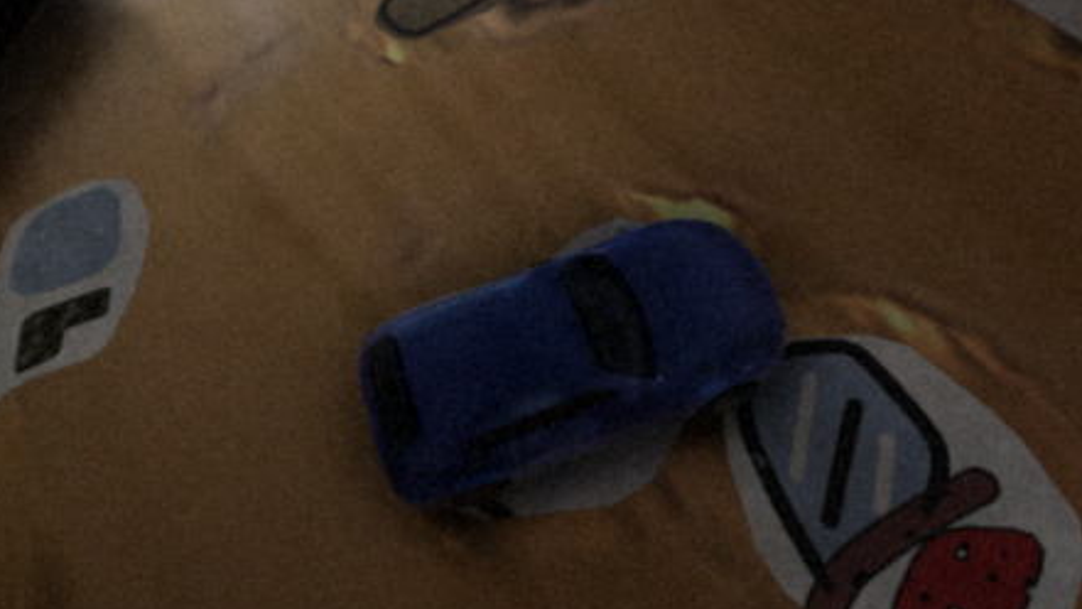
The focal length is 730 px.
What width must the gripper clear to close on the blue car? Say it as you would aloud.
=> three centimetres
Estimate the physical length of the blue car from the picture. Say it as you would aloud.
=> seven centimetres
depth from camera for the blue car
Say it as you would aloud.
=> eleven centimetres
